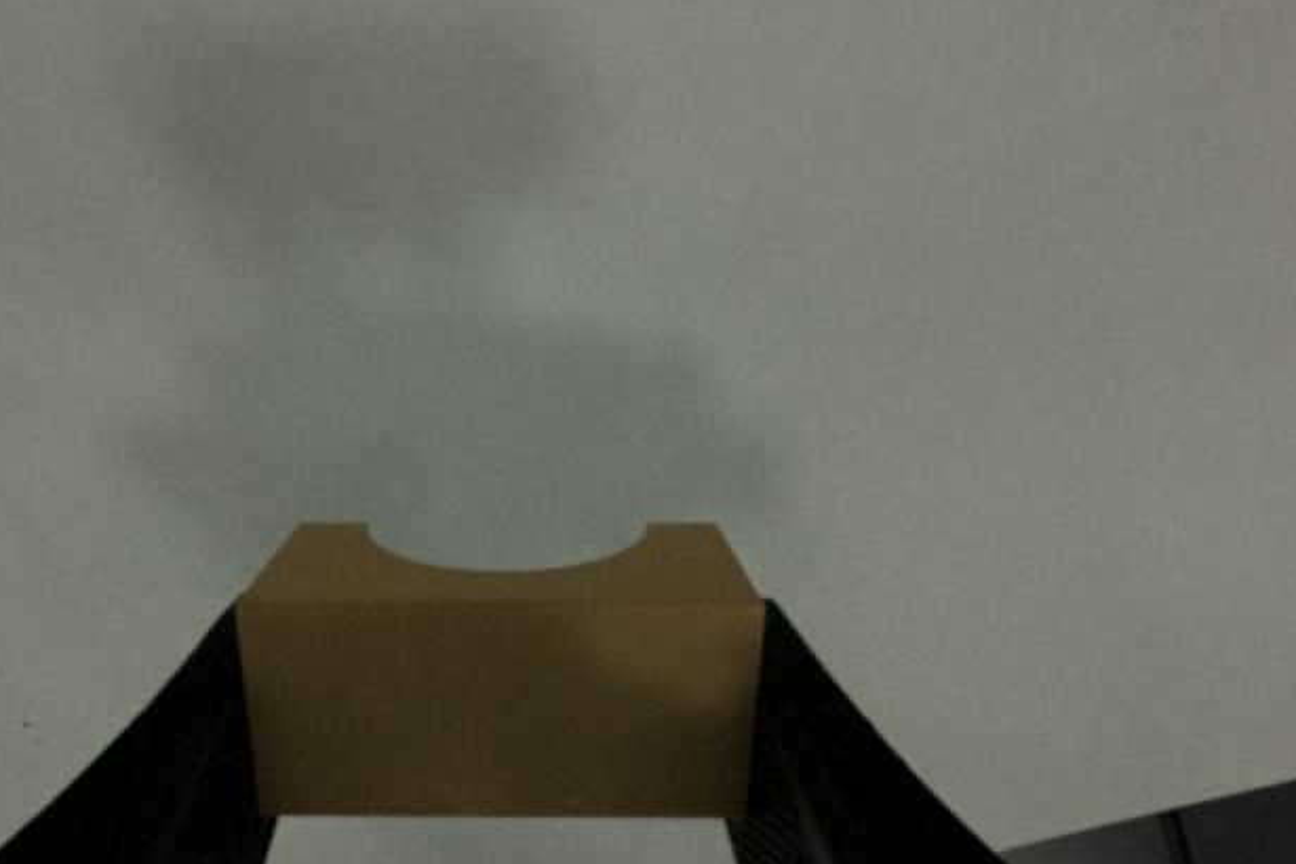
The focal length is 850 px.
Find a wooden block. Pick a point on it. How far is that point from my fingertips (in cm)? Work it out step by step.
Where the fingertips would meet: at (506, 637), depth ≈ 11.8 cm
Wooden block: at (329, 664), depth ≈ 9.5 cm
Ahead = object depth − fingertip depth = 9.5 − 11.8 = -2.3 cm
Right of the fingertips ≈ -1.9 cm
Down from the fingertips ≈ -0.1 cm
Total distance = √(ahead² + right² + down²) = √((-2.3)² + (-1.9)² + (-0.1)²) = 3.0 cm
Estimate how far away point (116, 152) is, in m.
0.175
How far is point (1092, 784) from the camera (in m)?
0.239
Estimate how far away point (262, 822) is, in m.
0.105
